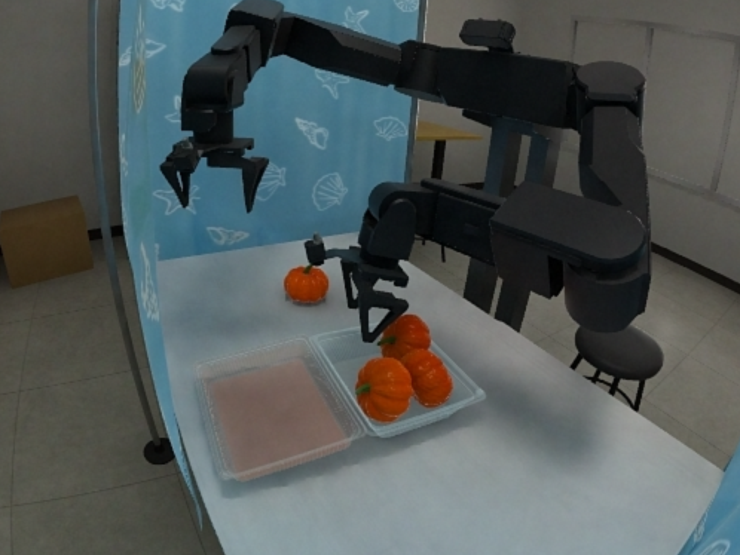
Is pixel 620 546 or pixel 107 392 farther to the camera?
pixel 107 392

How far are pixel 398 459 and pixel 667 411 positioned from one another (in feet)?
5.61

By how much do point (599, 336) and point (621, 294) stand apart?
42.09 inches

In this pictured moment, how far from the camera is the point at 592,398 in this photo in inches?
25.73

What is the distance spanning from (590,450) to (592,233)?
1.116ft

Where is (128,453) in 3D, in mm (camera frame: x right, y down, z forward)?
(-816, 614, 1292)

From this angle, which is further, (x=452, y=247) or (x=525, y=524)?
(x=452, y=247)

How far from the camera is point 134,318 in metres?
2.00

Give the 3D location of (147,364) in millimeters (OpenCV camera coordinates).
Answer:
(-942, 382, 1720)

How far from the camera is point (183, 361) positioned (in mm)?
673

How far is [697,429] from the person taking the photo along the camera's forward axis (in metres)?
1.50

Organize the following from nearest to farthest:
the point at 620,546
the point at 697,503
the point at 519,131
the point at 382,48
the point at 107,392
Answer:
the point at 620,546 → the point at 697,503 → the point at 382,48 → the point at 519,131 → the point at 107,392

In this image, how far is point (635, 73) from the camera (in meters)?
0.57

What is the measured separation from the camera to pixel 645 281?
14.99 inches

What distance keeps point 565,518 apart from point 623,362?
90.9cm

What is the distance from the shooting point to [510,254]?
47.7 cm

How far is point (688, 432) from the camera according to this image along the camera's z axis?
4.888ft
